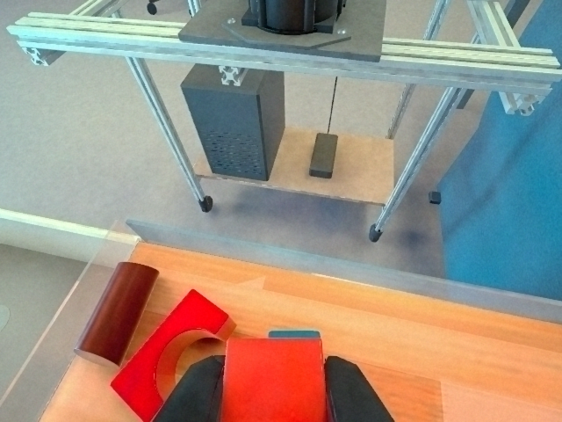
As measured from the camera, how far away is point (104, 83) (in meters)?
1.299

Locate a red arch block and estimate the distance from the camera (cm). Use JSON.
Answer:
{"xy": [185, 323], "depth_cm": 15.2}

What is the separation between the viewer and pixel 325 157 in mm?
707

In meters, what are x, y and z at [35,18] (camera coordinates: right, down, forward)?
(-0.275, -0.215, 0.304)

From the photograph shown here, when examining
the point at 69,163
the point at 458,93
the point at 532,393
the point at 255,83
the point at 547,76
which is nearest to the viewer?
the point at 532,393

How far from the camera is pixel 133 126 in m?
1.120

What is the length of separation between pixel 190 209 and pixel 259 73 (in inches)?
20.07

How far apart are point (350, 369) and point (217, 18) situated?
0.321 metres

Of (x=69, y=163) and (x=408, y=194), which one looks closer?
(x=408, y=194)

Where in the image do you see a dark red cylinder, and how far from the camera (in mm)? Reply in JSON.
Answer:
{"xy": [104, 324], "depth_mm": 156}

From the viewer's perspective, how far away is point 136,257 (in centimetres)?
20.8

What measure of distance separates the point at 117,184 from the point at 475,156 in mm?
1106

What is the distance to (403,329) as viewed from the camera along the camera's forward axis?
0.175 metres

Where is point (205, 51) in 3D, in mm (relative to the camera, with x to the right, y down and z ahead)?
(-77, -161, 274)

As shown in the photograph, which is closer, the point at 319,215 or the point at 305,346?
the point at 305,346

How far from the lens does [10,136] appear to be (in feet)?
3.633

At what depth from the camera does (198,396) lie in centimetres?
7.3

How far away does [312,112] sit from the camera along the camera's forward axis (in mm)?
1135

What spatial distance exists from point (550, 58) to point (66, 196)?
47.02 inches
